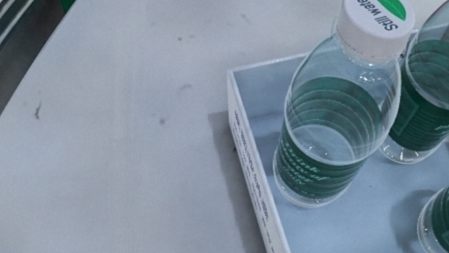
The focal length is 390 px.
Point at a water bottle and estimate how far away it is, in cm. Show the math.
Position in the image: (312, 149)
Edges: (285, 98), (384, 139)
Size in pixels = √((384 - 285)² + (139 - 98)²) = 107 px
Actual size ≈ 5.8 cm
Depth = focal length · actual size / size in pixels = 390 · 5.8 / 107 = 21.1 cm
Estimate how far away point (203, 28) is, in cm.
40.0
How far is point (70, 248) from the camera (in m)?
0.271
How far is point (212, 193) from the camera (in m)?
0.301
